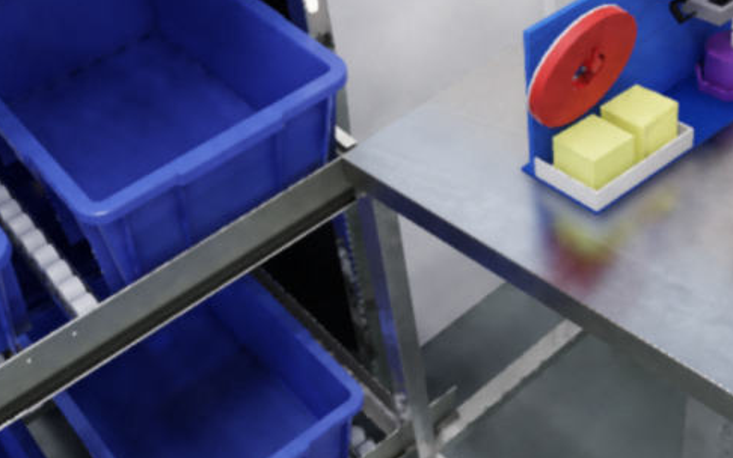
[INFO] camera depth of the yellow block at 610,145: 1.10 metres.
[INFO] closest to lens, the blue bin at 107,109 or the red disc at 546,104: The red disc.
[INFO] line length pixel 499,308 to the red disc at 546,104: 1.03 metres.
